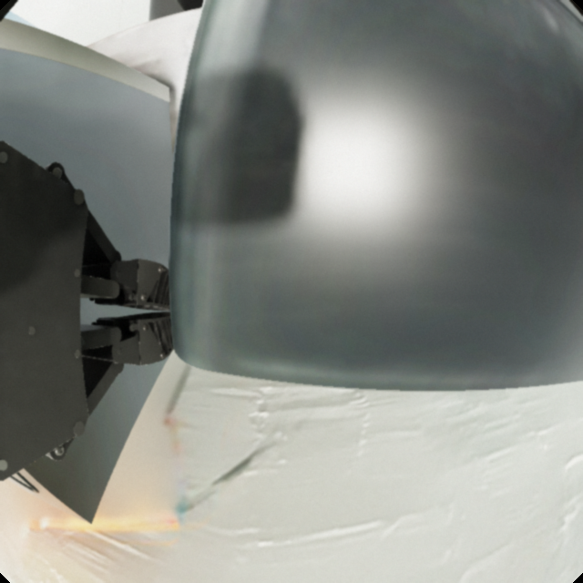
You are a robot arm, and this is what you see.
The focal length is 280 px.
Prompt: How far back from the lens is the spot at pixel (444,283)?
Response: 106 millimetres.

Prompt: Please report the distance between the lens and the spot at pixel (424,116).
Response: 78 millimetres.

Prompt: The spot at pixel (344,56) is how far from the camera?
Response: 69 millimetres.

